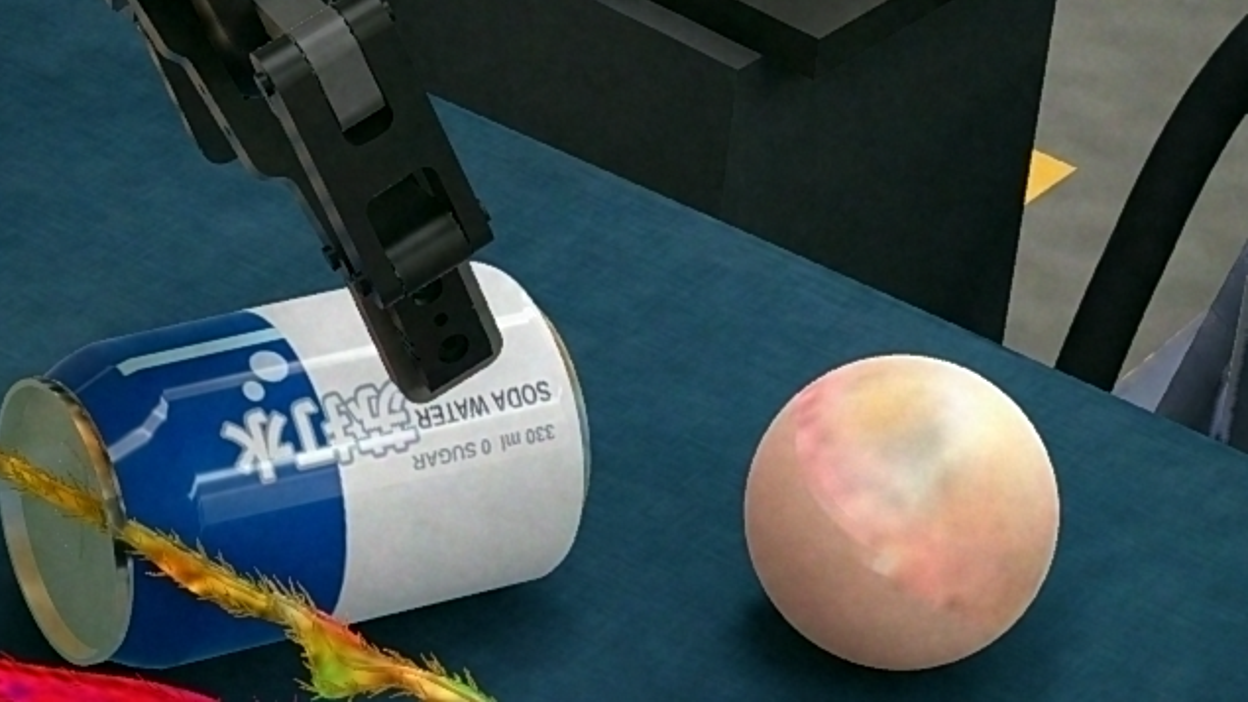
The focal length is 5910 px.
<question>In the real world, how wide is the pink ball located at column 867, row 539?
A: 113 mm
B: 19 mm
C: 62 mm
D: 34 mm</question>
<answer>C</answer>
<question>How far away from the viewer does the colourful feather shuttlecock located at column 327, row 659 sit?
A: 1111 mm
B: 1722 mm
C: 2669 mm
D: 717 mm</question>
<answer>A</answer>
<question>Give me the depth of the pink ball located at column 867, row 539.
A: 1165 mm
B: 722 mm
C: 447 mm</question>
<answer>A</answer>
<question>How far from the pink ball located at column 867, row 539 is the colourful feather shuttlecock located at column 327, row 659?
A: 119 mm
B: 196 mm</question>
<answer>A</answer>
